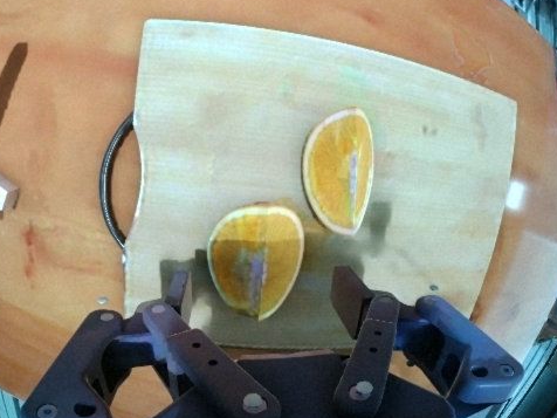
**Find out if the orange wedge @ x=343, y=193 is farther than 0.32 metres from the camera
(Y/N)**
N

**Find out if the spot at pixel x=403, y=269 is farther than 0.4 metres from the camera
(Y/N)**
N

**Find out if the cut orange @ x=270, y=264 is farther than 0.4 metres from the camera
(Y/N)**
N

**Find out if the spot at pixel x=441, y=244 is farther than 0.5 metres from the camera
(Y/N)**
N

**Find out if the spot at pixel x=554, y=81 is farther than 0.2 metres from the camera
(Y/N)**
Y

